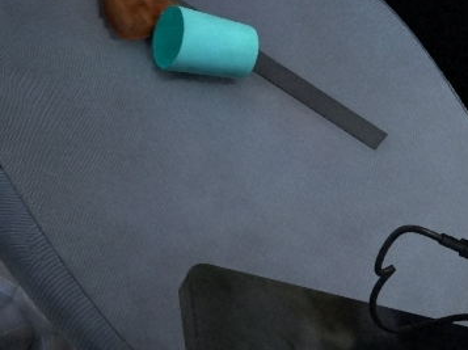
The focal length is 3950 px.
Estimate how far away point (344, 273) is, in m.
2.847
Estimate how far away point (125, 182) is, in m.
2.807
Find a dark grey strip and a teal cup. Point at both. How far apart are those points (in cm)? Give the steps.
Dark grey strip: at (374, 135), depth ≈ 297.8 cm
Teal cup: at (205, 51), depth ≈ 291.0 cm
Gap across the image ≈ 13.8 cm
Depth gap = 297.8 − 291.0 = 6.8 cm
Total distance = √(gap across the image² + depth gap²) = √(13.8² + 6.8²) = 15.4 cm
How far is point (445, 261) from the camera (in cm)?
291.3
